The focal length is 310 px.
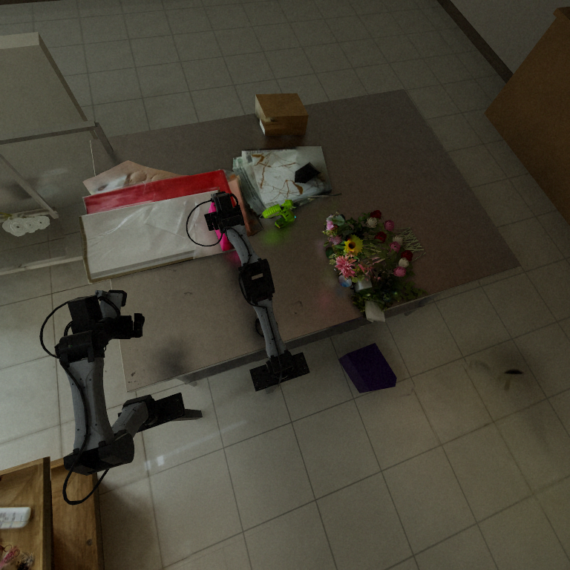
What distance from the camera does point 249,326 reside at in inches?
48.28

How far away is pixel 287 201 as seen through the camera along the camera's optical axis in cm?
129.9

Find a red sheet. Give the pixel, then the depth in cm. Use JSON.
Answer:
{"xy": [109, 200], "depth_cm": 136.9}

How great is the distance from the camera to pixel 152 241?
1314 mm

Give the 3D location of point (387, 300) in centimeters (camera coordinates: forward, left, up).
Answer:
(127.0, -41.1, -6.4)

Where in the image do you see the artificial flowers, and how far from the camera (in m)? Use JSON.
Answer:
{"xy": [349, 241], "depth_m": 1.229}

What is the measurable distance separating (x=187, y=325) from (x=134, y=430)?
1.442 ft

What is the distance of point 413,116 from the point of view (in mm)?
1770

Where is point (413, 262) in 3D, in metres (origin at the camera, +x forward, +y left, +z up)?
(1.403, -0.571, 0.101)

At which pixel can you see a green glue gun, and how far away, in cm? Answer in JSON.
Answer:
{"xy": [286, 211], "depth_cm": 133.6}

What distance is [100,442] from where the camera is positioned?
0.64m

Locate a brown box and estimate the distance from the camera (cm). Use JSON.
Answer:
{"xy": [285, 115], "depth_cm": 152.1}

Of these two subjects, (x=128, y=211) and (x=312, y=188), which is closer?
(x=128, y=211)

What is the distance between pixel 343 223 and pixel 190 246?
25.44 inches

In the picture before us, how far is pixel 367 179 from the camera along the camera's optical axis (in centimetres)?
156.2

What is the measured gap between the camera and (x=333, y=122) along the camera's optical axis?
66.67 inches

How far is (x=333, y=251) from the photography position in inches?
54.38

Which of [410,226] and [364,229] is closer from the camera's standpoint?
[364,229]

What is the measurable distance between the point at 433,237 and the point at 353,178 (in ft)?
1.56

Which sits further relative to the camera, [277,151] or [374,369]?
[374,369]

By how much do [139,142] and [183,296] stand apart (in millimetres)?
840
